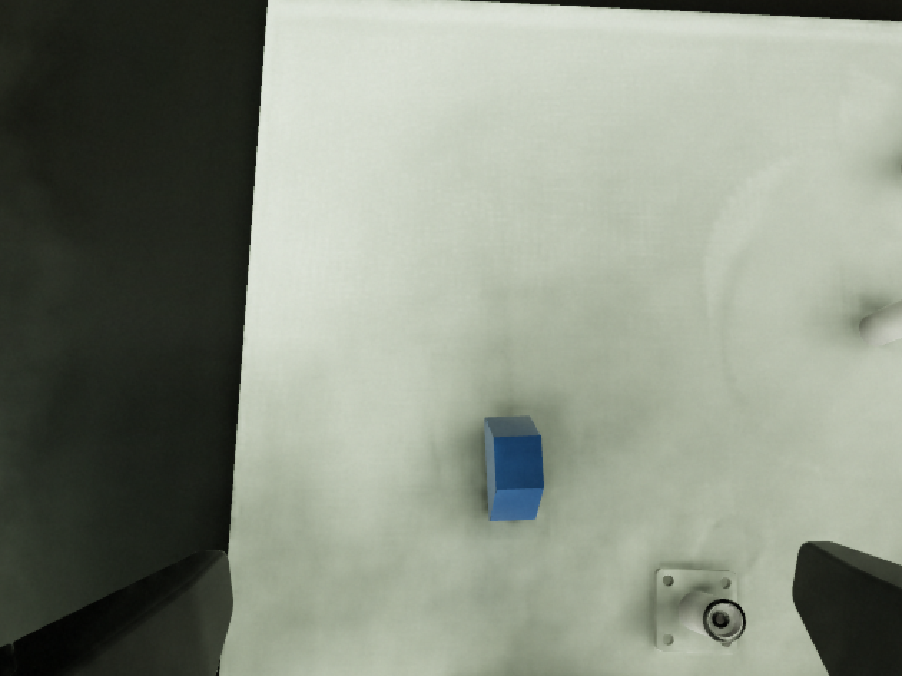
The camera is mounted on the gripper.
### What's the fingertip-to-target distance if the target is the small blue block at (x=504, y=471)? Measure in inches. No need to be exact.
1 in

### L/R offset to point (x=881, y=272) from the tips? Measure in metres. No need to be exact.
right 0.09 m

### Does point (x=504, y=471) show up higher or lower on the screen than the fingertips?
higher

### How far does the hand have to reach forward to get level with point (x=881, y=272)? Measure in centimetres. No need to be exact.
7 cm

